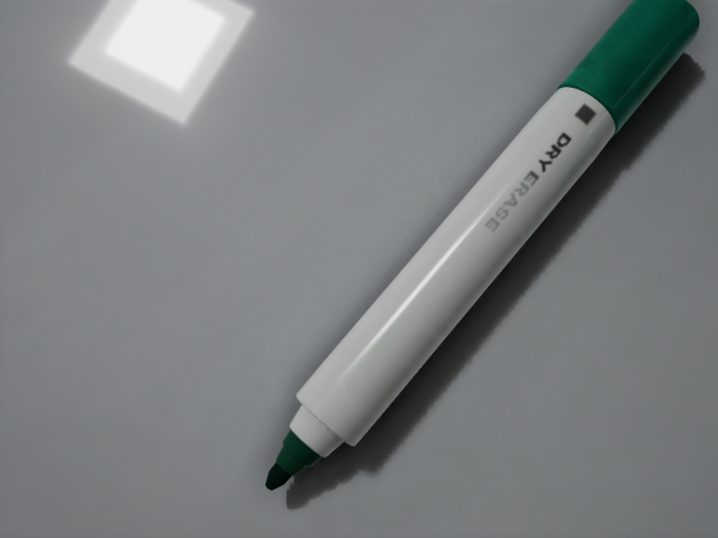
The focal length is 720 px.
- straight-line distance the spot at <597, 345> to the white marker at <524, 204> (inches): 1.6
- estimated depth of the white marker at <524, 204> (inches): 6.7
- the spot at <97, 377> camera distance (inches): 7.3
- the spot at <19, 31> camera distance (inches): 8.1
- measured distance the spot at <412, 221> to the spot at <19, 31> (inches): 4.9
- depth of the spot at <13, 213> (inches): 7.7
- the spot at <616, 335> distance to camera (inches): 7.1
